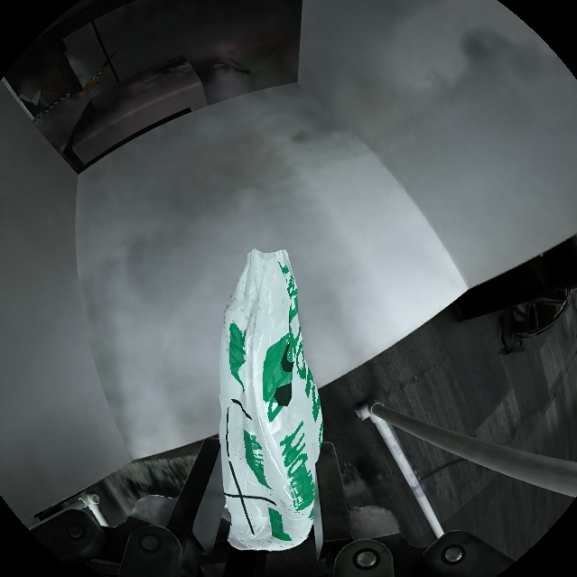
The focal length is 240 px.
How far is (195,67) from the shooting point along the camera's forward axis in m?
0.646

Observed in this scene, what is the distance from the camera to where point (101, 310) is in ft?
0.488

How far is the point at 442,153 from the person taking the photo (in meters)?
0.126

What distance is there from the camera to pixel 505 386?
0.635 meters

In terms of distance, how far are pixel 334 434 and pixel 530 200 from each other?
2.311 feet

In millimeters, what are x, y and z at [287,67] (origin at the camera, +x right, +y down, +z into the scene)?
(-5, -1027, 810)

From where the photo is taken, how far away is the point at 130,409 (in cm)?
13.1

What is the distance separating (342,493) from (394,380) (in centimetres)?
71.4

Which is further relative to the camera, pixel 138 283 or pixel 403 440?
pixel 403 440

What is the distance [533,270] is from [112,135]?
1122 mm

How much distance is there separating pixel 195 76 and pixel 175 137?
544 millimetres

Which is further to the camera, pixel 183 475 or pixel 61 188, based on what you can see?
pixel 183 475

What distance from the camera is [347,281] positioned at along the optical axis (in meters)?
0.159

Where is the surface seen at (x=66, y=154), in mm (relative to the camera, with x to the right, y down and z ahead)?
(-688, -413, 451)

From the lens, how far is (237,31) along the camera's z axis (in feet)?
1.822

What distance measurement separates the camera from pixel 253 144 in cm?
19.2
